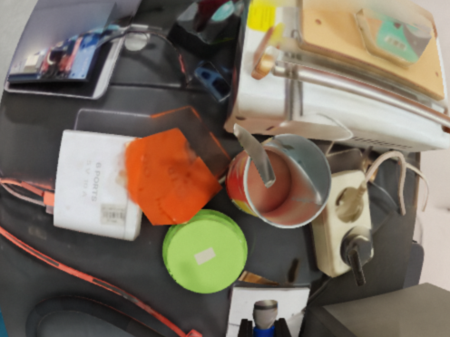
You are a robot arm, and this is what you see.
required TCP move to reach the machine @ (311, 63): right by 4.3 centimeters, up by 20.1 centimeters, forward by 4.9 centimeters
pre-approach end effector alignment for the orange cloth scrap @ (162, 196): left by 8.3 centimeters, up by 8.8 centimeters
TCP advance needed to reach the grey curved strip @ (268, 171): 3.9 centimeters
